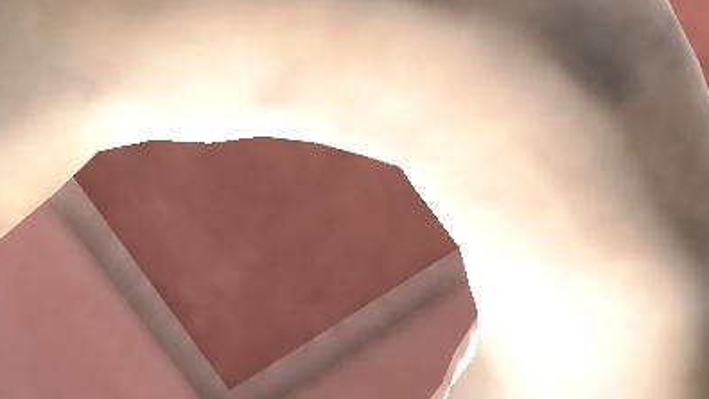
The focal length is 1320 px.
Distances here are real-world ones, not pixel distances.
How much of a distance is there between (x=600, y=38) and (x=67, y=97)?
0.03m

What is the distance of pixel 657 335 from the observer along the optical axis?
2.83 inches

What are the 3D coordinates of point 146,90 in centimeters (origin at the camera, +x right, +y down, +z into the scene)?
(-1.0, -0.5, 6.1)

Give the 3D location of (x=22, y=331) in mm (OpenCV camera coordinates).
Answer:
(-55, 22, 219)

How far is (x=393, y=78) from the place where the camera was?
0.06 m

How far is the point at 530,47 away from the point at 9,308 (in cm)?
17.3

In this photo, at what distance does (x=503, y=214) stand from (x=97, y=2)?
2.3 centimetres

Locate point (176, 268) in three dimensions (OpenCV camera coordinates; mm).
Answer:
(-38, 15, 283)

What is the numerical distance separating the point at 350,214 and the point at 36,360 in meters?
0.09

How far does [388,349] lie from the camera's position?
0.28 meters

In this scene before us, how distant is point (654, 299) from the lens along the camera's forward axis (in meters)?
0.07

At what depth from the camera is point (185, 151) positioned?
27.7 centimetres

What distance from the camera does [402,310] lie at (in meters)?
0.29

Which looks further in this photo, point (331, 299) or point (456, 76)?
point (331, 299)

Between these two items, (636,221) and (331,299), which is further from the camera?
(331,299)

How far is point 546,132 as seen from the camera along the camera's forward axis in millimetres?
64

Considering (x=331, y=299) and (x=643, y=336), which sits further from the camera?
(x=331, y=299)

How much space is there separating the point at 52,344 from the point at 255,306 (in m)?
0.07

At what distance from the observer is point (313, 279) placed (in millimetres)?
287

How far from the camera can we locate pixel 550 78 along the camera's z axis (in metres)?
0.06
